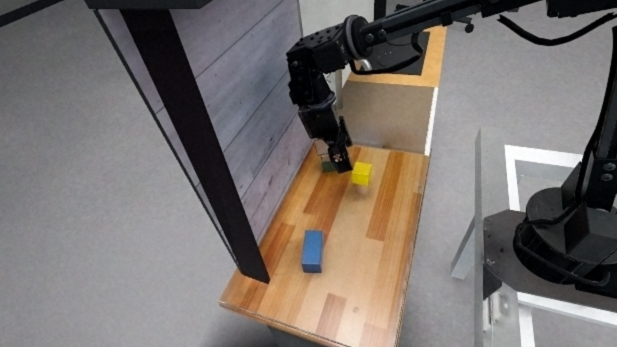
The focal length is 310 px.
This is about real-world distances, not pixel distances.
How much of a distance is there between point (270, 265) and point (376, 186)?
0.796 feet

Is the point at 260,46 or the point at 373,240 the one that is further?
the point at 373,240

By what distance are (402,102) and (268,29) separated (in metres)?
0.441

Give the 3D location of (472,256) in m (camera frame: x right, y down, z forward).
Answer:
(0.458, 0.232, 0.882)

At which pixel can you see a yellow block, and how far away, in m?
[359,173], 0.540 m

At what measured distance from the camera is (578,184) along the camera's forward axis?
0.339m

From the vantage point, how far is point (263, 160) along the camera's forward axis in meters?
0.491

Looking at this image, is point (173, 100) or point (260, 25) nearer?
point (173, 100)

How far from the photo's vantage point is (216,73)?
0.348 m

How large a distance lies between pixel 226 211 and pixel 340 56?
22.0cm

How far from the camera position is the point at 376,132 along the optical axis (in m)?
0.703

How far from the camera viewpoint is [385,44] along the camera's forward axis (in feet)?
3.255

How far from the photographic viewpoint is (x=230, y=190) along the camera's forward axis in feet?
1.129

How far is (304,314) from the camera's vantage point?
1.452ft

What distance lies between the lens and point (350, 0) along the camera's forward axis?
781 mm

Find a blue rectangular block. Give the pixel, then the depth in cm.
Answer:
(309, 258), 47.0 cm

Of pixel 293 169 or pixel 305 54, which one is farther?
pixel 293 169

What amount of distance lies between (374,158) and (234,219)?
1.167ft

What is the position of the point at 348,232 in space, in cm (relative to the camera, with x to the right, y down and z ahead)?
(6.7, 9.9, 52.9)
